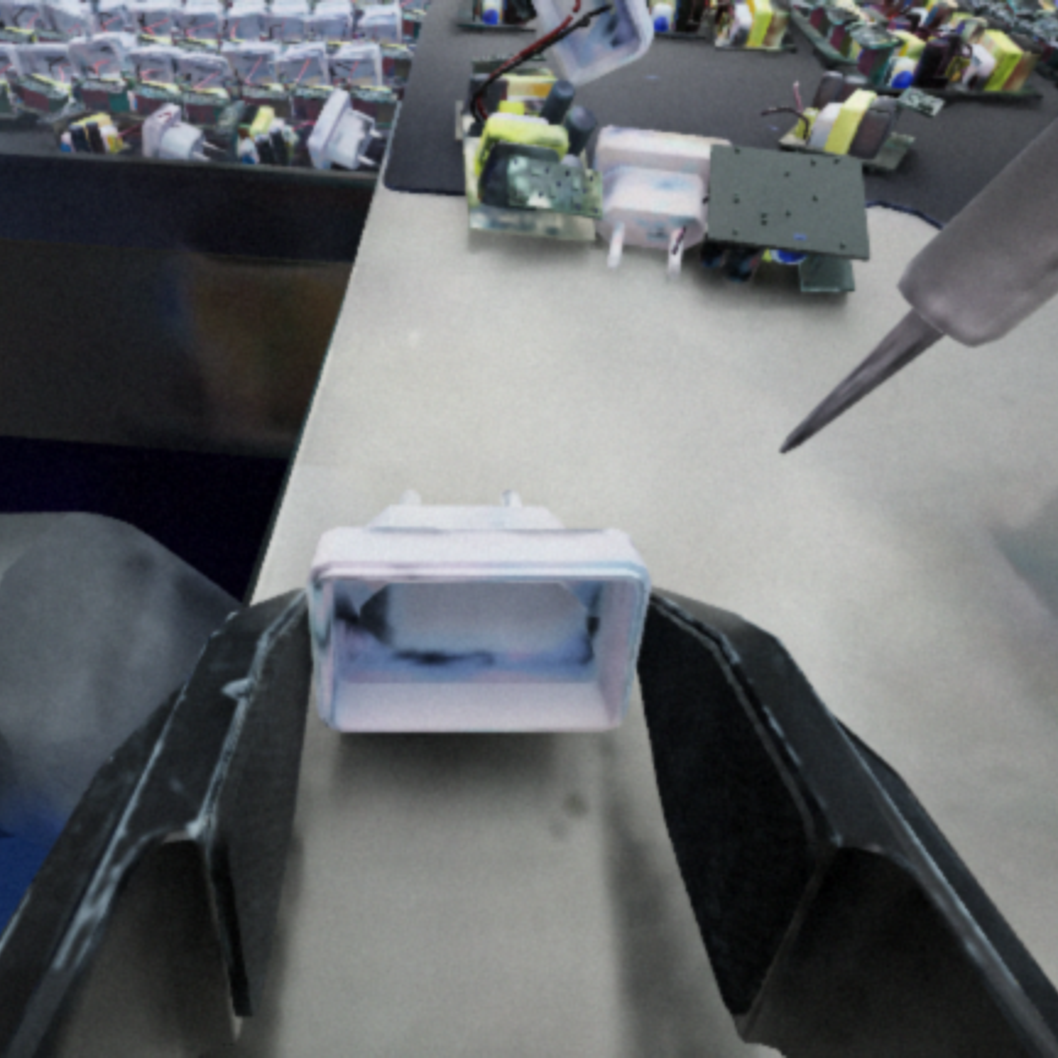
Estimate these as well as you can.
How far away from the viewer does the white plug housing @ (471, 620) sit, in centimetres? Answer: 11.0 cm
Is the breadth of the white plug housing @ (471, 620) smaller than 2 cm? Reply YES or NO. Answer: NO
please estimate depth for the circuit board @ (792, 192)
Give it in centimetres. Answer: 21.5 cm
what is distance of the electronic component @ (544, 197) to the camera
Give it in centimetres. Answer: 21.5 cm
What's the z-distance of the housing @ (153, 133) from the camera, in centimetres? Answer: 45.7 cm
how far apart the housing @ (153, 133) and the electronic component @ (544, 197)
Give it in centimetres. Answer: 35.8 cm
